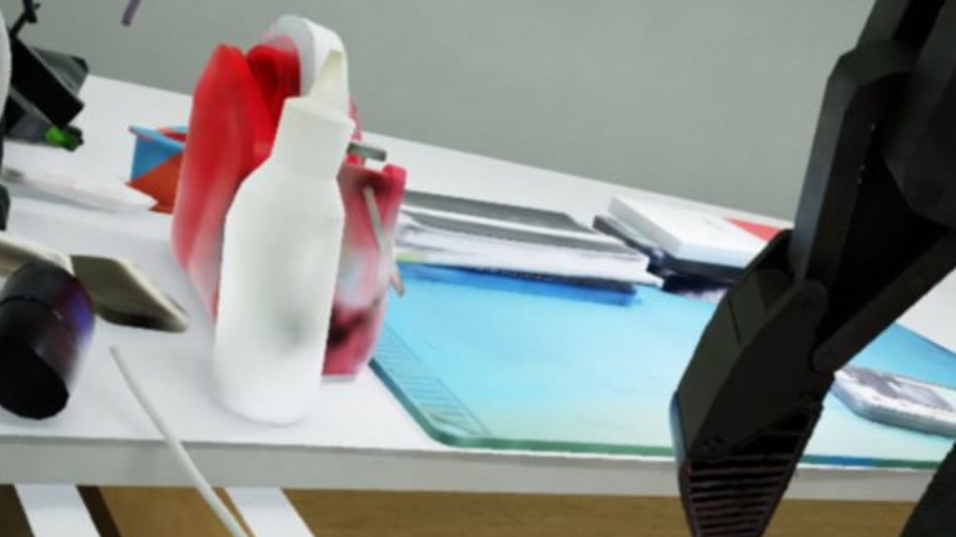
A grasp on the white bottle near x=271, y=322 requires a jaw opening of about 4 cm.
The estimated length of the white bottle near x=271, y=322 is 8 cm.
